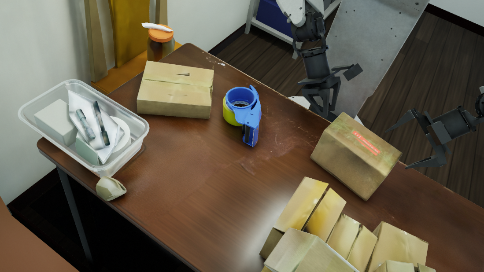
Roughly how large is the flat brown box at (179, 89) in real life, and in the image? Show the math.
Physical size: about 18.7 cm
Opposite edges: (140, 86), (212, 92)
Size in the image = sqrt((212 - 140)^2 + (92 - 86)^2) = 72 px
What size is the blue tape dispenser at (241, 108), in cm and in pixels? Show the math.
Physical size: about 15.5 cm
Opposite edges: (239, 86), (245, 142)
Size in the image = sqrt((245 - 239)^2 + (142 - 86)^2) = 56 px
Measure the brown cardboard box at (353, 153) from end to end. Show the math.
Physical size: about 17.2 cm
Opposite edges: (324, 130), (385, 178)
Size in the image = sqrt((385 - 324)^2 + (178 - 130)^2) = 78 px
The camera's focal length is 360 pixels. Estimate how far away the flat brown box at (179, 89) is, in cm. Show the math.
Distance from the camera = focal length * physical size / size in the image = 360 * 18.7 / 72 = 93.5 cm
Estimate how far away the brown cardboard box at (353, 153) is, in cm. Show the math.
Distance from the camera = focal length * physical size / size in the image = 360 * 17.2 / 78 = 79.4 cm
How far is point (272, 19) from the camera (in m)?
2.48
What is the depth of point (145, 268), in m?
1.39
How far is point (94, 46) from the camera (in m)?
1.29
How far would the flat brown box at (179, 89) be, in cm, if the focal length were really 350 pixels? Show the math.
Distance from the camera = focal length * physical size / size in the image = 350 * 18.7 / 72 = 90.9 cm
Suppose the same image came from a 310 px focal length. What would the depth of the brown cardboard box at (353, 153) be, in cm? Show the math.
Distance from the camera = focal length * physical size / size in the image = 310 * 17.2 / 78 = 68.4 cm
